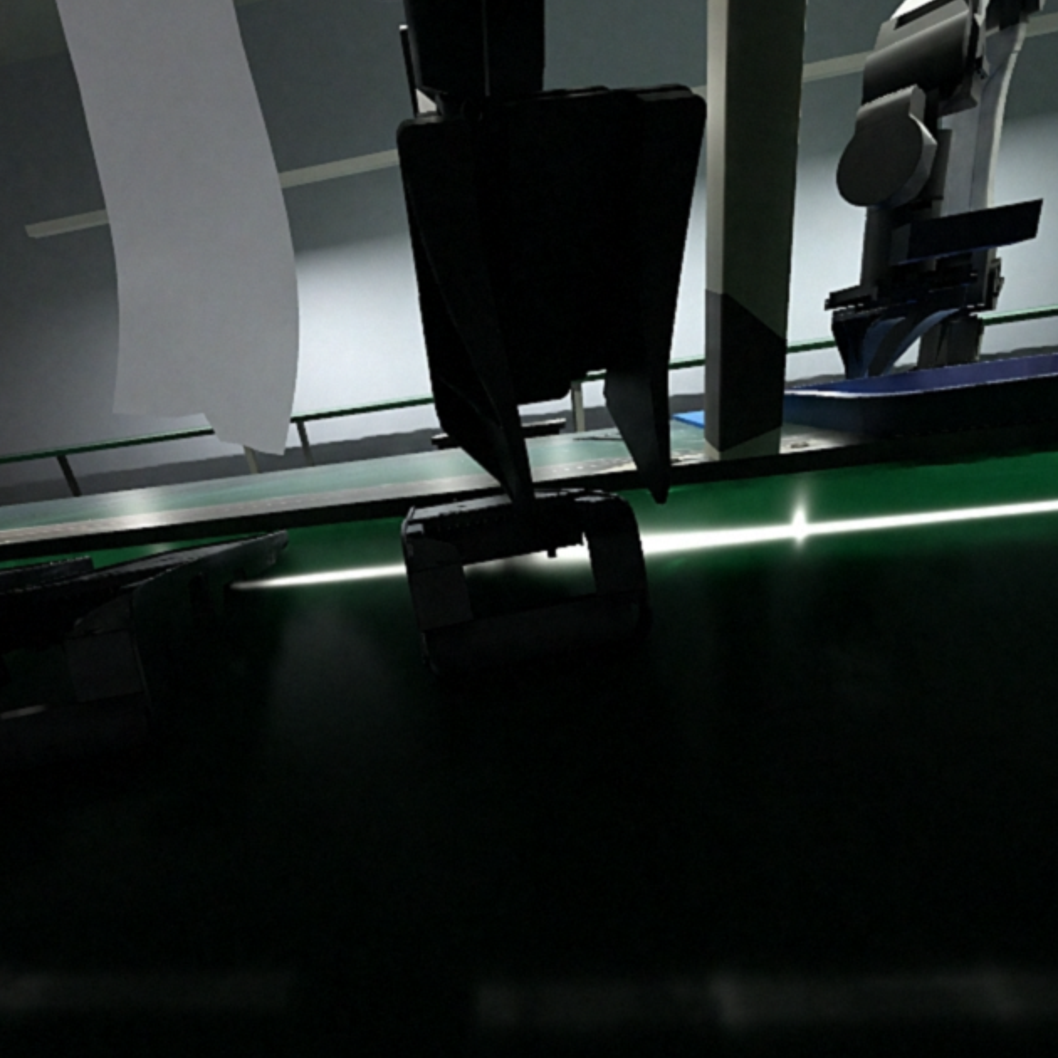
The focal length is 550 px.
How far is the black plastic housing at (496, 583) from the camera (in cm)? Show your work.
Real size ≈ 7.7 cm
Edges: (411, 598), (644, 558)
Apparent size = √((644 - 411)² + (598 - 558)²) = 236 px
Depth = focal length · real size / apparent size = 550 · 7.7 / 236 = 17.9 cm
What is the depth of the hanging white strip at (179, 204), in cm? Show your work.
Real size ≈ 10.5 cm
Edges: (107, 215), (281, 190)
Apparent size = √((281 - 107)² + (215 - 190)²) = 176 px
Depth = focal length · real size / apparent size = 550 · 10.5 / 176 = 32.8 cm
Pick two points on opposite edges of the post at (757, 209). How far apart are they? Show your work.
Real size ≈ 5.1 cm
Edges: (707, 209), (794, 210)
Apparent size = √((794 - 707)² + (210 - 209)²) = 87 px
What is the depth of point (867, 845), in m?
0.106
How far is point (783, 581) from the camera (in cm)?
21.9
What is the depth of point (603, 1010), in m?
0.086
